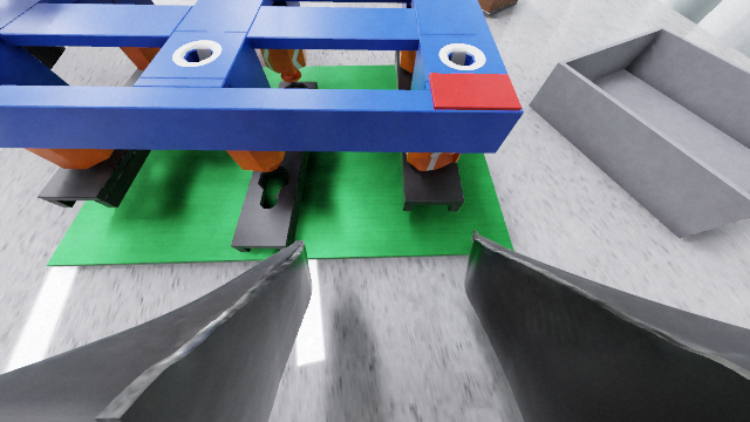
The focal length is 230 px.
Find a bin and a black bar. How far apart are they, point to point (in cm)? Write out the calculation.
Bin: at (650, 145), depth ≈ 12.9 cm
Black bar: at (418, 189), depth ≈ 11.2 cm
Offset across the image ≈ 13.5 cm
Depth offset = 12.9 - 11.2 = 1.7 cm
Straight-line distance = √(offset across the image² + depth offset²) = √(13.5² + 1.7²) = 13.6 cm
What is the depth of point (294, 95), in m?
0.066
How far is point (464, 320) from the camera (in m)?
0.115
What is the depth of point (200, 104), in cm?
6.4
